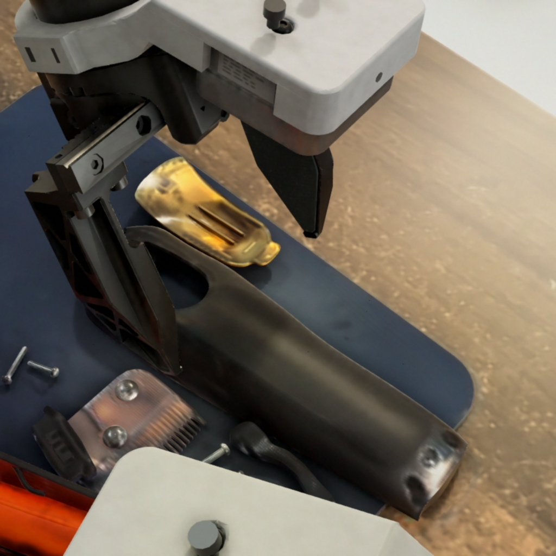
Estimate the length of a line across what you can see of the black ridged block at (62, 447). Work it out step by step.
Actual size ≈ 2.5 cm
Edges: (42, 418), (82, 477)
Size in pixels = sqrt((82 - 42)^2 + (477 - 418)^2) = 71 px
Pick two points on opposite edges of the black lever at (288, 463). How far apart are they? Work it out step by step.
Actual size ≈ 3.8 cm
Edges: (233, 427), (327, 490)
Size in pixels = sqrt((327 - 233)^2 + (490 - 427)^2) = 113 px
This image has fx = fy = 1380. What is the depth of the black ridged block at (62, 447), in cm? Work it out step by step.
Distance from the camera = focal length * actual size / size in pixels = 1380 * 2.5 / 71 = 48.6 cm
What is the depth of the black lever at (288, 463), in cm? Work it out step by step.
Distance from the camera = focal length * actual size / size in pixels = 1380 * 3.8 / 113 = 46.4 cm
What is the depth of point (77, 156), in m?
0.367
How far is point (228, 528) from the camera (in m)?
0.247
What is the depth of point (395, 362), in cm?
49.0
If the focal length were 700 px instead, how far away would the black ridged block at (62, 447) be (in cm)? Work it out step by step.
Distance from the camera = focal length * actual size / size in pixels = 700 * 2.5 / 71 = 24.6 cm
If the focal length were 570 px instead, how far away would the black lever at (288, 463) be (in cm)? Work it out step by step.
Distance from the camera = focal length * actual size / size in pixels = 570 * 3.8 / 113 = 19.2 cm
